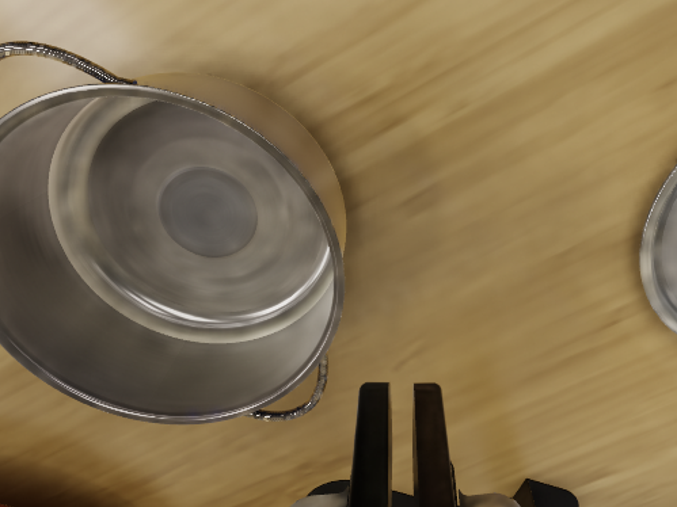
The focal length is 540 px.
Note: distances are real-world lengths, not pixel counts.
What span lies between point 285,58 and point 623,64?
12.5 cm

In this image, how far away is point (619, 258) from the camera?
0.719 feet

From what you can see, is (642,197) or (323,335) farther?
(642,197)

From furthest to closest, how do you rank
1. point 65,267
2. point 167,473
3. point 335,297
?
point 167,473 → point 65,267 → point 335,297

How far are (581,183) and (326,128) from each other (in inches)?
4.13

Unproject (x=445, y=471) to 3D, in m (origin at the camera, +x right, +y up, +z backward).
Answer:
(0.021, -0.041, -0.101)

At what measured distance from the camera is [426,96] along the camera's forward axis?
19.8 centimetres

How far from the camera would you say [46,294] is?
0.710 feet

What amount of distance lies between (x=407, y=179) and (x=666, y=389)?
6.62 inches

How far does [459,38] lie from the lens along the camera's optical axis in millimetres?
188

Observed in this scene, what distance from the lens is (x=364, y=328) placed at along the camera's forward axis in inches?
9.75

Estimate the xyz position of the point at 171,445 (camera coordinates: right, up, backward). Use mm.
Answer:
(-81, -97, -290)

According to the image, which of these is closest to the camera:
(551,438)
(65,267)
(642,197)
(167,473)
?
(642,197)

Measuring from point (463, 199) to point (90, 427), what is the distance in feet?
0.71

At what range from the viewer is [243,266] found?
0.24m

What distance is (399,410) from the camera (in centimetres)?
26.7

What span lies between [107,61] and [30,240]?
0.07m

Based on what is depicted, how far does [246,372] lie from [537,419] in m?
0.15

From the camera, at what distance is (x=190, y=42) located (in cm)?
20.0

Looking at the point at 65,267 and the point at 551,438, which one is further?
the point at 551,438

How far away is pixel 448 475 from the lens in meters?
0.10

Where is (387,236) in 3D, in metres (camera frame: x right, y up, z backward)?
(0.022, 0.007, -0.226)

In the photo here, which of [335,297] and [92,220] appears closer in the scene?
[335,297]
